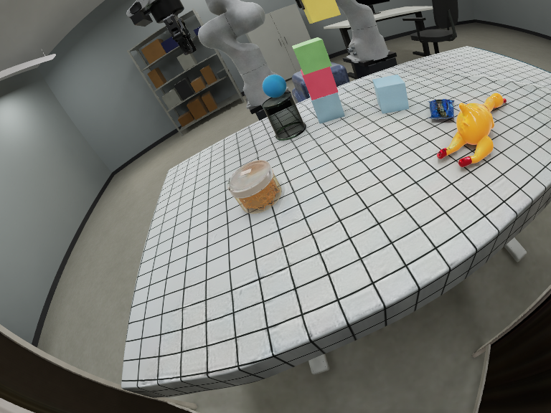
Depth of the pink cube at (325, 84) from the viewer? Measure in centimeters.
Around 54.6 cm.
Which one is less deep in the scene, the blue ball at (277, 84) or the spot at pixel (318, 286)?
The spot at pixel (318, 286).
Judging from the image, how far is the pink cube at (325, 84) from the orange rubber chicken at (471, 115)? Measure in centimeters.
Around 34.7 cm.
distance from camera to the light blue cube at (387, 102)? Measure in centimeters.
Around 51.4 cm.
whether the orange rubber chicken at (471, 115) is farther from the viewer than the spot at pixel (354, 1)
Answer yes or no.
No.
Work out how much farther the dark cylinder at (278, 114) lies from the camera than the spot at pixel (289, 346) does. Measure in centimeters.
Around 31.4 cm.
